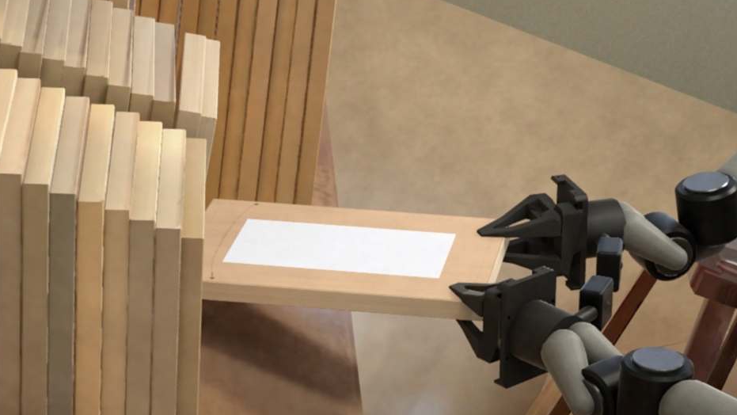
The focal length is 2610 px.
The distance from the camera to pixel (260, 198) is 277 cm.
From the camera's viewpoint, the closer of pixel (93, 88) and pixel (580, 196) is pixel (93, 88).
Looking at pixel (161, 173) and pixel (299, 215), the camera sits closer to pixel (161, 173).
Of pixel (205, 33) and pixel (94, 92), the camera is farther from pixel (205, 33).
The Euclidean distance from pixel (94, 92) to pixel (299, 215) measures 51 cm.
